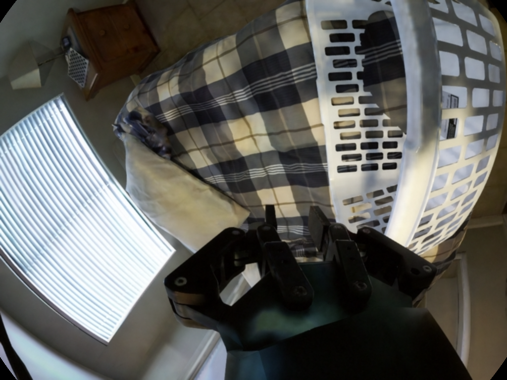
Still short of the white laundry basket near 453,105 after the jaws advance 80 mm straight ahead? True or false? True
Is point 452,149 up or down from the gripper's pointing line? In the gripper's frame, the vertical direction toward point 452,149 is up.
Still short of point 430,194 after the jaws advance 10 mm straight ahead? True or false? True
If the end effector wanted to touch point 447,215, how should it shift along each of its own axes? The hand-frame displacement from the fingertips to point 447,215 is 26.4 cm right, 3.3 cm down and 4.8 cm forward.
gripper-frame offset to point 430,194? You'd move 17.6 cm right, 1.1 cm up and 2.2 cm forward.
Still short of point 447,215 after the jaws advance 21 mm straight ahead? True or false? True
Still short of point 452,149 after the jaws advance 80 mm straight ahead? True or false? True
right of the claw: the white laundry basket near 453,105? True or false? True
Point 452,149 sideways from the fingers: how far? 37.9 cm right to line up with point 452,149.
